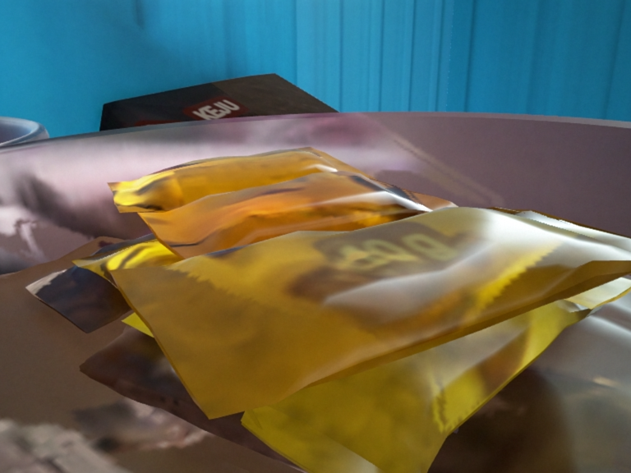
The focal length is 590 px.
Q: Which object has the greater depth, the surface at (77, 241) or the snack packet near (459, 277)? Answer in a sentence.
A: Given the surface at (77, 241) and the snack packet near (459, 277), the farther one from the lens is the surface at (77, 241).
Q: Given the surface at (169, 326) and the surface at (16, 178), return the one closer to the camera. Answer in a sentence.
A: The nearer to the camera, of the surface at (169, 326) and the surface at (16, 178), is the surface at (169, 326).
Q: Does the surface at (601, 151) lie beyond 420 mm of the camera?
A: No
Q: Please report the distance between the lens and the surface at (231, 203). Answer in a sentence.
A: The range from the camera to the surface at (231, 203) is 134 mm.
